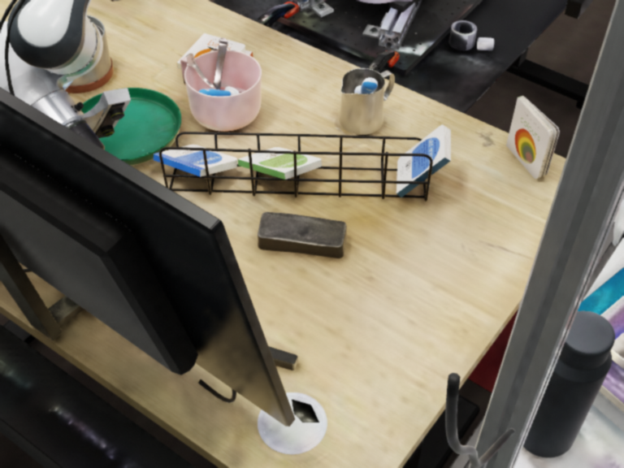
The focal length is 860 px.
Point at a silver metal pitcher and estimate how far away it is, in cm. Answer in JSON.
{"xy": [355, 118], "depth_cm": 141.1}
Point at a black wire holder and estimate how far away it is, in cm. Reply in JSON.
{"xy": [427, 183], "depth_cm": 128.8}
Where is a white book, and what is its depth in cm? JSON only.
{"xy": [527, 147], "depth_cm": 136.1}
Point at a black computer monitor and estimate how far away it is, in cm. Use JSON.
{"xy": [66, 236], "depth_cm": 78.5}
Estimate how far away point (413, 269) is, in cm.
124.0
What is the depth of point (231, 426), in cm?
106.6
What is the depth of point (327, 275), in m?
1.231
